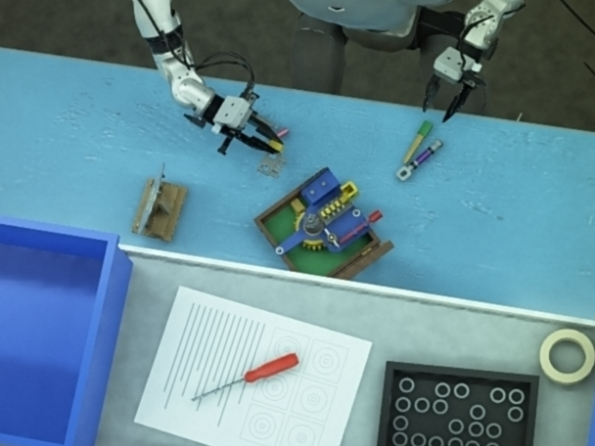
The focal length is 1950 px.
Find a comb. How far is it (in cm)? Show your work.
Location: (276, 161)
Endpoints: (267, 175), (281, 144)
Size in the image = sqrt((281 - 267)^2 + (175 - 144)^2) = 34 px
Actual size ≈ 5.7 cm
Distance from the camera = focal length * actual size / size in the image = 1950 * 5.7 / 34 = 326.9 cm
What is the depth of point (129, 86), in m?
3.45
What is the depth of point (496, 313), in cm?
278.1
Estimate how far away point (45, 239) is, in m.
2.81
